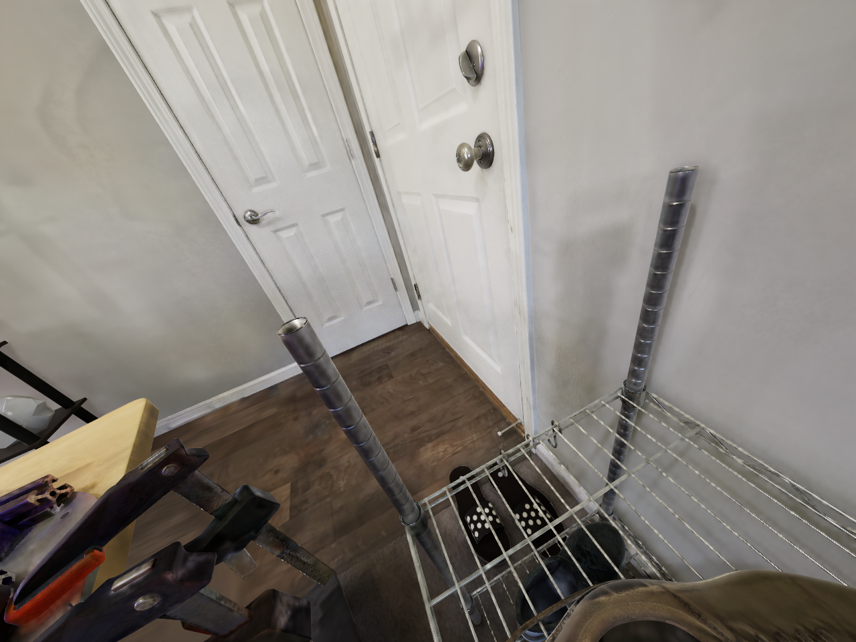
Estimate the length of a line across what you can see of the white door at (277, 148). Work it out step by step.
Real span ≈ 62.3 cm
Endpoints: (217, 185), (335, 114)
Apparent span = √((335 - 217)² + (185 - 114)²) = 138 px
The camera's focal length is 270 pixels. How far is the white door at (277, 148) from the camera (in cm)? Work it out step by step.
Depth = focal length × real span / apparent span = 270 × 62.3 / 138 = 121.9 cm
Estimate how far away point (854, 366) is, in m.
0.237
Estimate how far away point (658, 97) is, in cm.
28.2
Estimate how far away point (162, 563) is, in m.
0.134
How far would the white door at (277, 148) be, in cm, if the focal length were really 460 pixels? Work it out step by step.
Depth = focal length × real span / apparent span = 460 × 62.3 / 138 = 207.7 cm
